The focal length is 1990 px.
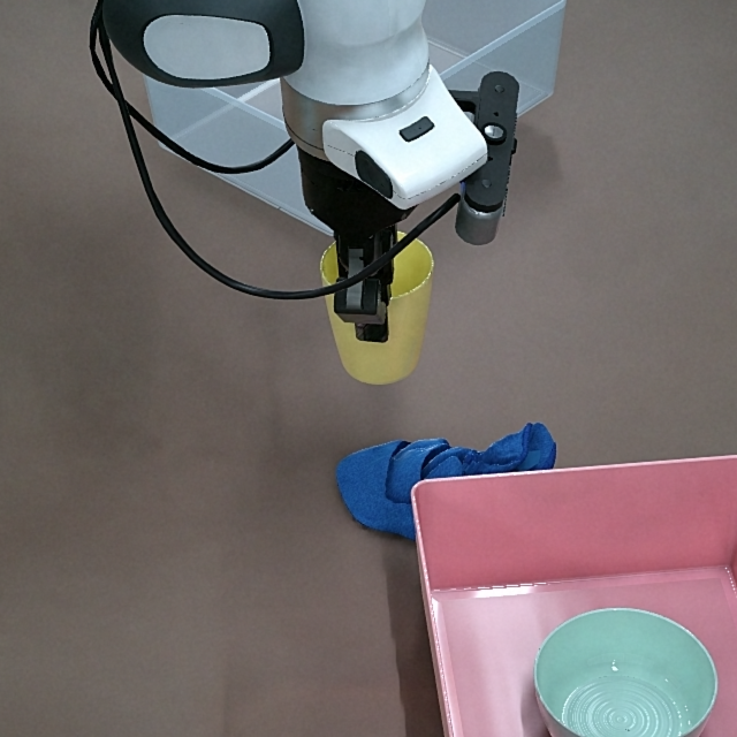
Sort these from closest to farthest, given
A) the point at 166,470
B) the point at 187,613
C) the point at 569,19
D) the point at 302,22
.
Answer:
the point at 302,22 → the point at 187,613 → the point at 166,470 → the point at 569,19

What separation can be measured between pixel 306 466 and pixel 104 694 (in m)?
0.259

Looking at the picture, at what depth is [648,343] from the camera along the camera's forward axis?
1625 mm

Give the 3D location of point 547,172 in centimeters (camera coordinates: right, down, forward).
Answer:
(16.3, -17.9, 181.3)

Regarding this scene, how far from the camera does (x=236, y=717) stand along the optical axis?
1335mm

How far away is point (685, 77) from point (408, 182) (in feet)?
2.863

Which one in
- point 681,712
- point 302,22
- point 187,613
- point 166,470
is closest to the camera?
point 302,22

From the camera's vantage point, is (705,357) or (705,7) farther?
(705,7)

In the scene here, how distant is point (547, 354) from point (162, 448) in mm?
322

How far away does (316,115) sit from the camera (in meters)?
1.143

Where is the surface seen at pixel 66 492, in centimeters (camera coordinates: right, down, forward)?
(-22.8, 9.3, 150.5)

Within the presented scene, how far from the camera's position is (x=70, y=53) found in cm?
198.6

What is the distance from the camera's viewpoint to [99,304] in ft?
5.505

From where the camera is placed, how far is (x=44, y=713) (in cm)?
134.1

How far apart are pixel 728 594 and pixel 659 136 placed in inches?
23.00

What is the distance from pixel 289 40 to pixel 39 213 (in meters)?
0.734

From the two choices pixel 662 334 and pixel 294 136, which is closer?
pixel 294 136

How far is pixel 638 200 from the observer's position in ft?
5.827

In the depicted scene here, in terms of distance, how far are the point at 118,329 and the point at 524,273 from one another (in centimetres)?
34.7

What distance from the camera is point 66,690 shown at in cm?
135.6

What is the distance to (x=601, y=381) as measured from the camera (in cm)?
159.0

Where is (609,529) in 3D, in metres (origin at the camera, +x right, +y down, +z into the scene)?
(0.169, 0.113, 1.396)

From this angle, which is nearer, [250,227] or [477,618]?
[477,618]
